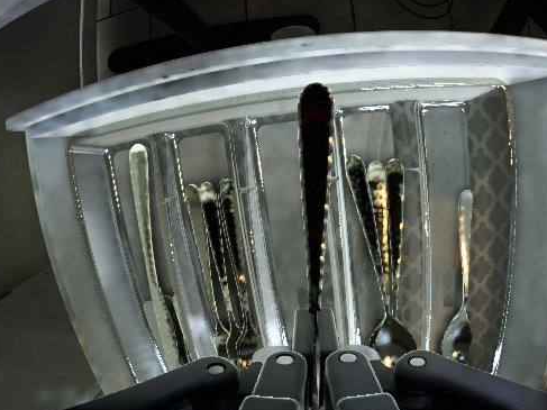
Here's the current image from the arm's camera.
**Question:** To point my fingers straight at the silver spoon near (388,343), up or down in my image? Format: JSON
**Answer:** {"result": "down"}

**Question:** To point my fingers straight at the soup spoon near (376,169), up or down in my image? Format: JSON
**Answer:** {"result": "up"}

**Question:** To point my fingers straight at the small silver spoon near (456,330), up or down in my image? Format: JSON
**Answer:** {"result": "down"}

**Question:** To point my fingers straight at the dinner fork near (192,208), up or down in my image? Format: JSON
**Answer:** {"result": "up"}

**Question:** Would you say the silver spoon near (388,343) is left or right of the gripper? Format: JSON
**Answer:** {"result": "right"}

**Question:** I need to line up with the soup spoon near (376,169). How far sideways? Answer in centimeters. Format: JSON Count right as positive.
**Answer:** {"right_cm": 4.9}

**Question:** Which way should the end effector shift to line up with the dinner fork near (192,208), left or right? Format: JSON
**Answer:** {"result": "left"}

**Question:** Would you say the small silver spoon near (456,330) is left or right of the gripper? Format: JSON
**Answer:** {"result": "right"}

